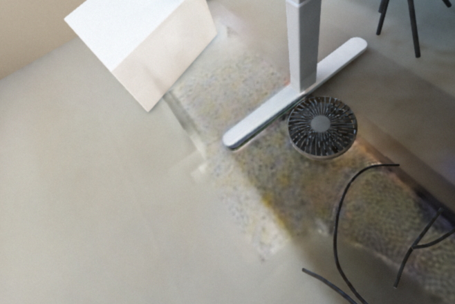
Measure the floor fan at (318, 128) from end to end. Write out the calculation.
Real size ≈ 20.7 cm
Endpoints: (287, 128), (357, 128)
Size in the image = 357 - 287 = 70 px
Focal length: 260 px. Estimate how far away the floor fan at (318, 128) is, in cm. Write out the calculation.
Distance = focal length * real size / size in the image = 260 * 20.7 / 70 = 76.9 cm
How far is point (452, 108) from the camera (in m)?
0.82
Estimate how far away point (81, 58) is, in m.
1.34
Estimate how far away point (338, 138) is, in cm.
74.8
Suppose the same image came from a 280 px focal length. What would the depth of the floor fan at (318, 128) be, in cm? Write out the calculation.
Distance = focal length * real size / size in the image = 280 * 20.7 / 70 = 82.8 cm
